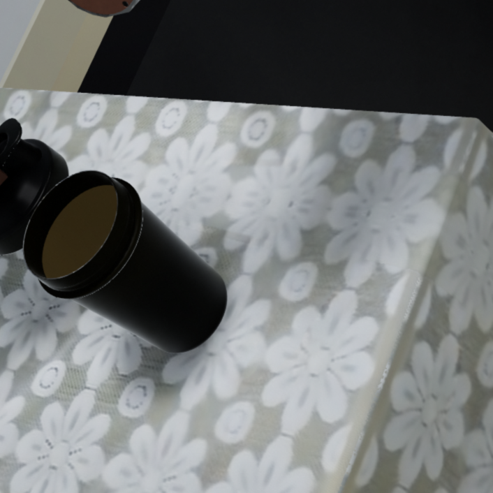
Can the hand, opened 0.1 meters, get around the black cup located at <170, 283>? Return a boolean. true
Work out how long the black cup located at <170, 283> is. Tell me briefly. Taking its longest dimension, the black cup located at <170, 283> measures about 0.149 meters.
